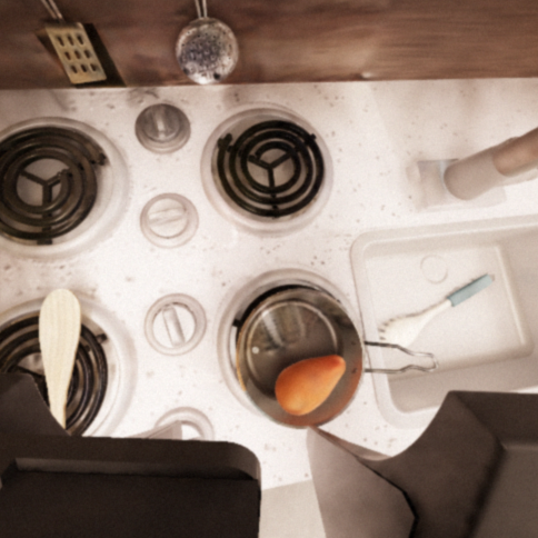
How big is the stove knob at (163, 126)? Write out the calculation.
Real size ≈ 3.8 cm
Opposite edges: (146, 110), (175, 138)
Apparent size = sqrt((175 - 146)^2 + (138 - 110)^2) = 40 px
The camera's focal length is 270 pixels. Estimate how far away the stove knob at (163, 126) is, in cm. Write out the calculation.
Depth = focal length * real size / apparent size = 270 * 3.8 / 40 = 25.6 cm
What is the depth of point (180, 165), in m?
0.27
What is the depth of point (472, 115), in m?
0.32
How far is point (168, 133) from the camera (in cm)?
25.5
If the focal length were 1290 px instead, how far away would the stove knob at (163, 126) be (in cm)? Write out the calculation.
Depth = focal length * real size / apparent size = 1290 * 3.8 / 40 = 122.5 cm
